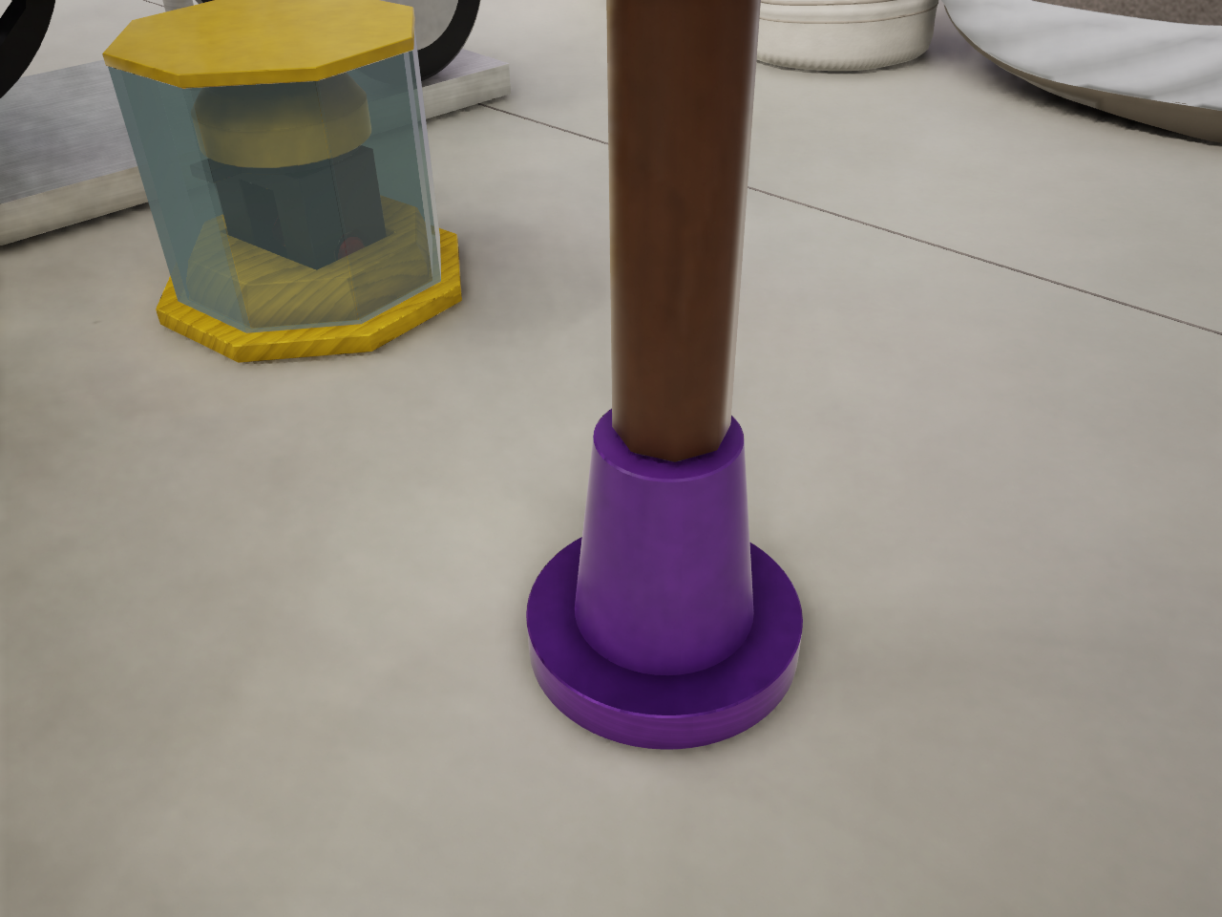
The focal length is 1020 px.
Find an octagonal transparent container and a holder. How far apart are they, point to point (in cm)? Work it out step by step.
Octagonal transparent container: pixel (282, 162), depth ≈ 22.8 cm
Holder: pixel (694, 620), depth ≈ 15.4 cm
Offset in the image plane ≈ 12.5 cm
Depth offset = 22.8 - 15.4 = 7.4 cm
Straight-line distance = √(offset in the image plane² + depth offset²) = √(12.5² + 7.4²) = 14.5 cm
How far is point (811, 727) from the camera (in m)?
0.162
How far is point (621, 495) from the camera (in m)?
0.145
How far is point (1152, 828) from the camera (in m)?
0.147
